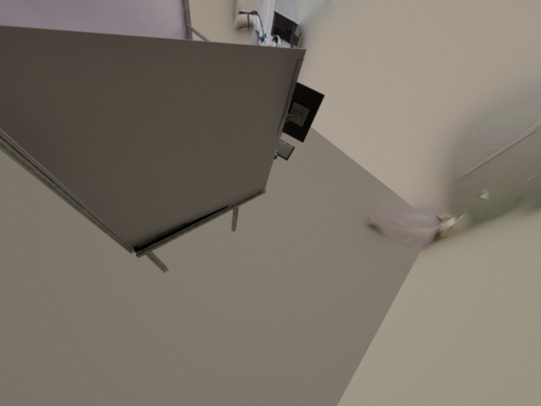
What's the depth to the surface at x=184, y=75? Report lengths in inches.
22.9 inches
Report the depth value at the surface at x=112, y=91. Report lengths in inches.
19.8 inches
I'd like to know how much farther the surface at x=188, y=189 is than the surface at x=109, y=142 from where the camera is. Report lengths in inches.
15.8 inches
I want to know how far the surface at x=159, y=104 is from the surface at x=184, y=75. Report lengths in inches.
5.2 inches
What's the camera depth reading for the surface at x=283, y=149? Report lengths in inches.
53.7 inches
How far is the surface at x=159, y=104 from where the picture was taken? Report lengths in inches.
23.7 inches
distance from camera to the surface at x=184, y=17? Report lengths in inches.
51.7 inches
